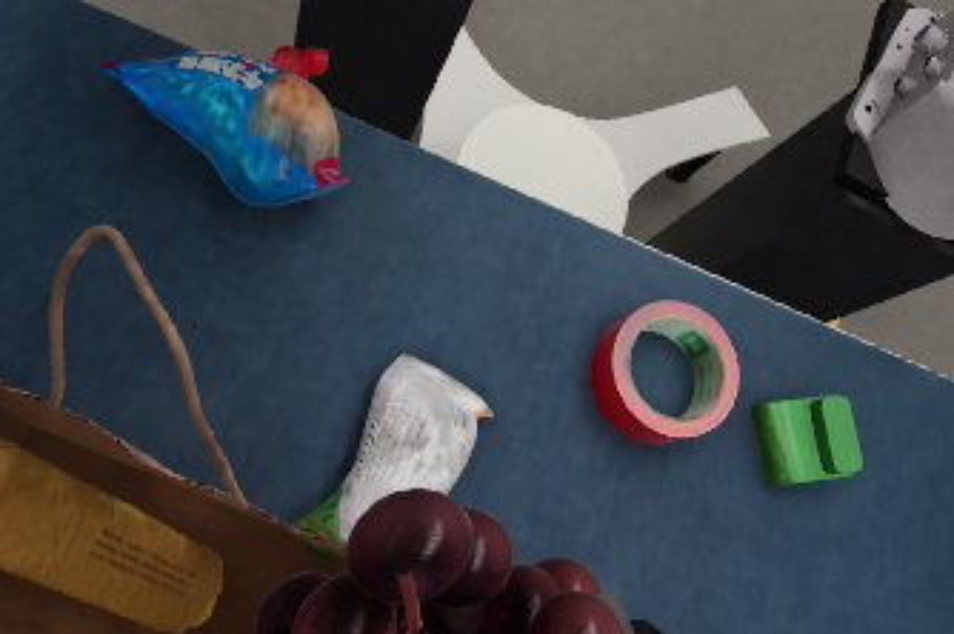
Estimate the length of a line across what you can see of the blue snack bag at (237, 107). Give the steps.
Real span ≈ 7.2 cm
Edge pixels: (199, 148), (278, 65)
Apparent span = sqrt((278 - 199)^2 + (148 - 65)^2) = 115 px
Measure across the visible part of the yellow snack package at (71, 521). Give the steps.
Real span ≈ 5.1 cm
Edge pixels: (40, 584), (90, 486)
Apparent span = sqrt((90 - 40)^2 + (584 - 486)^2) = 110 px
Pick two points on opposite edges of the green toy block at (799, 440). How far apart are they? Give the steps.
Real span ≈ 7.2 cm
Edge pixels: (757, 446), (856, 432)
Apparent span = sqrt((856 - 757)^2 + (446 - 432)^2) = 100 px
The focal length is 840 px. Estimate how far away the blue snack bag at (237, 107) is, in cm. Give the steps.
Distance = focal length * real span / apparent span = 840 * 7.2 / 115 = 52.6 cm
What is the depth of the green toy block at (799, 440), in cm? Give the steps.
Distance = focal length * real span / apparent span = 840 * 7.2 / 100 = 60.5 cm
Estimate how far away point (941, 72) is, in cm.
68.4
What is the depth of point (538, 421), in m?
0.615
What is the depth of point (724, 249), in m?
0.930
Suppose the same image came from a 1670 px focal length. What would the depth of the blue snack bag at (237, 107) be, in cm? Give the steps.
Distance = focal length * real span / apparent span = 1670 * 7.2 / 115 = 104.6 cm
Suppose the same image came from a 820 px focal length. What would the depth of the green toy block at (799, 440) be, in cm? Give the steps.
Distance = focal length * real span / apparent span = 820 * 7.2 / 100 = 59.0 cm
